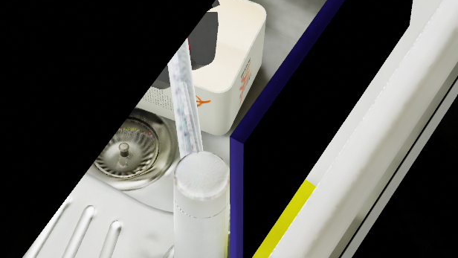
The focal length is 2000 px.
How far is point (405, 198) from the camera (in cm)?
255.6
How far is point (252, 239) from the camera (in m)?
1.612
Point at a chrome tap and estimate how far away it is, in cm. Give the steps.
Pixel: (188, 116)
Edge pixels: (182, 82), (197, 154)
Apparent size = √((197 − 182)² + (154 − 82)²) = 74 px
True size ≈ 7.0 cm
Distance from the camera = focal length × true size ÷ apparent size = 2000 × 7.0 ÷ 74 = 189.2 cm
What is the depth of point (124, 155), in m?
2.208
